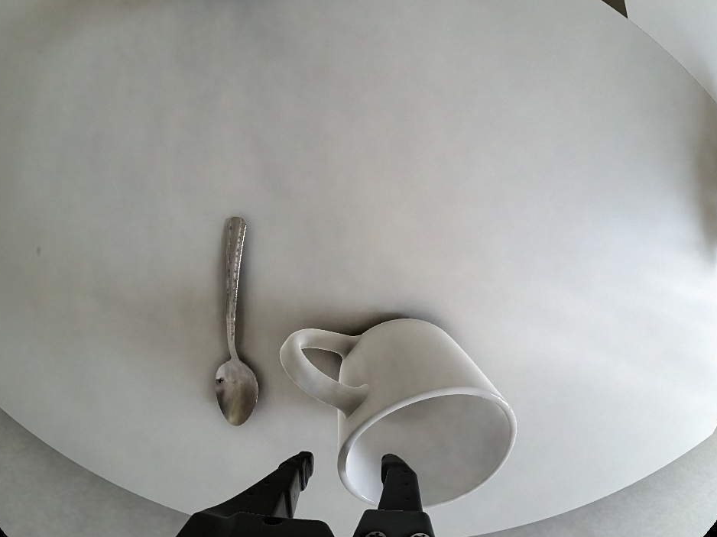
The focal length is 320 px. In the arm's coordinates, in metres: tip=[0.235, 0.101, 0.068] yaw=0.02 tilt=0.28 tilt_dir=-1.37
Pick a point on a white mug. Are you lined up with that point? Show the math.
White mug: pixel (387, 369)
Where the gripper would land: (340, 378)
Gap right in the picture ≈ 0.022 m
Gap up in the picture ≈ 0.041 m
Picture right, in the arm's axes = (cos(yaw), sin(yaw)) = (cos(0.02), sin(0.02)) = (1.000, 0.020)
Picture up, in the arm's axes = (-sin(yaw), cos(yaw)) = (-0.020, 1.000)
Move = gap right × picture right + gap up × picture up = 0.022 × (1.000, 0.020) + 0.041 × (-0.020, 1.000) = (0.021, 0.041) m
New position = tip + move = (0.235, 0.101) + (0.021, 0.041) = (0.256, 0.142) m
Length of the move = √(0.021² + 0.041²) = 0.046 m
Lined up (within 0.02 m)? 0.046 ≥ 0.02, so no
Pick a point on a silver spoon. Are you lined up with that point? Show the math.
Silver spoon: pixel (239, 389)
Where the gripper would land: (340, 378)
Gap right in the picture ≈ -0.072 m
Gap up in the picture ≈ -0.014 m
Picture right, in the arm's axes = (cos(yaw), sin(yaw)) = (cos(0.02), sin(0.02)) = (1.000, 0.020)
Picture up, in the arm's axes = (-sin(yaw), cos(yaw)) = (-0.020, 1.000)
Move = gap right × picture right + gap up × picture up = -0.072 × (1.000, 0.020) + (-0.014) × (-0.020, 1.000) = (-0.072, -0.015) m
New position = tip + move = (0.235, 0.101) + (-0.072, -0.015) = (0.163, 0.086) m
Length of the move = √((-0.072)² + (-0.015)²) = 0.074 m
Lined up (within 0.02 m)? 0.074 ≥ 0.02, so no
